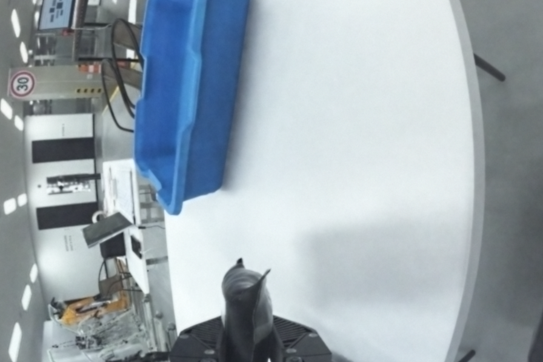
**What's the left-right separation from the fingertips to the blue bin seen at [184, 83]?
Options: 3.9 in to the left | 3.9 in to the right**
3.9 in to the left

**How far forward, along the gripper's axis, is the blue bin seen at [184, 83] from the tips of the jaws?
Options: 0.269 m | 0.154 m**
0.269 m

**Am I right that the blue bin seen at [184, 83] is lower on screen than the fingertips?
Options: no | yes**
no

